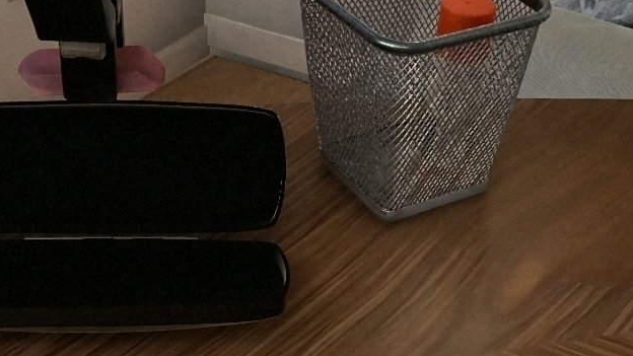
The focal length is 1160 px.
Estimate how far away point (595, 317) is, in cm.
53.4
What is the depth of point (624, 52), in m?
1.256
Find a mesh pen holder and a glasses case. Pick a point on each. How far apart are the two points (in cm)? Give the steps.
Mesh pen holder: pixel (392, 190), depth ≈ 56.5 cm
Glasses case: pixel (56, 169), depth ≈ 53.9 cm
Offset in the image plane ≈ 15.7 cm
Depth offset = 56.5 - 53.9 = 2.6 cm
Total distance = √(offset in the image plane² + depth offset²) = √(15.7² + 2.6²) = 15.9 cm
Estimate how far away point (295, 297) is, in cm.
53.0
